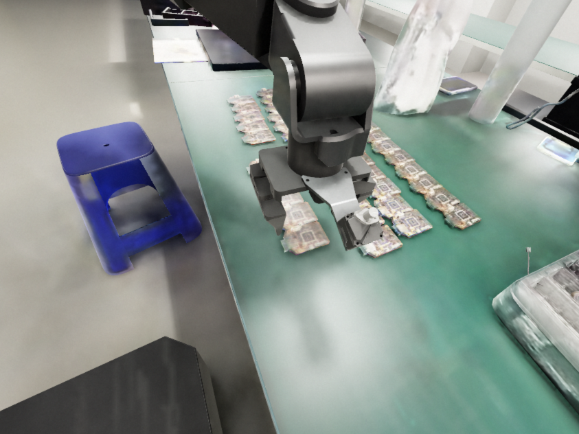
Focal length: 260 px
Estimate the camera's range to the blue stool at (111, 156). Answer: 86.5 cm
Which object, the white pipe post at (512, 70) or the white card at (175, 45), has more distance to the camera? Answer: the white card
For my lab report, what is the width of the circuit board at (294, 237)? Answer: 3.8 cm
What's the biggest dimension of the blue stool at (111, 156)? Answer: 48.4 cm
